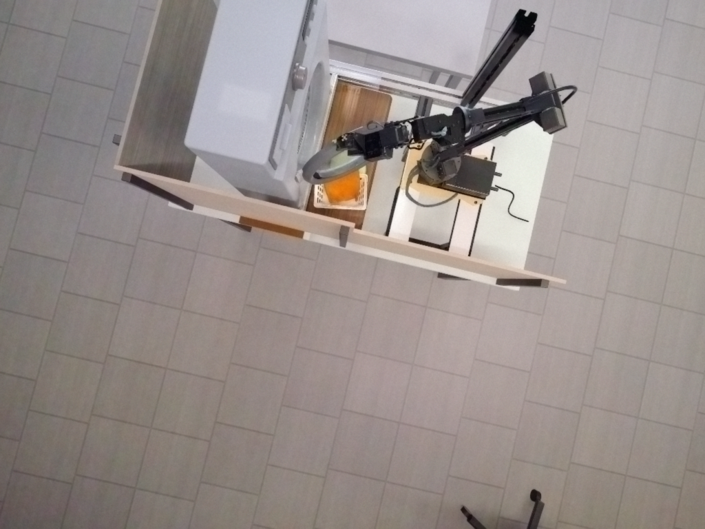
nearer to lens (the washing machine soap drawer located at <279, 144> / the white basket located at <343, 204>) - The washing machine soap drawer.
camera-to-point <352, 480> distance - 1.96 m.
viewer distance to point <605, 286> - 2.04 m.
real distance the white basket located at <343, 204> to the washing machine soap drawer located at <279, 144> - 0.45 m.
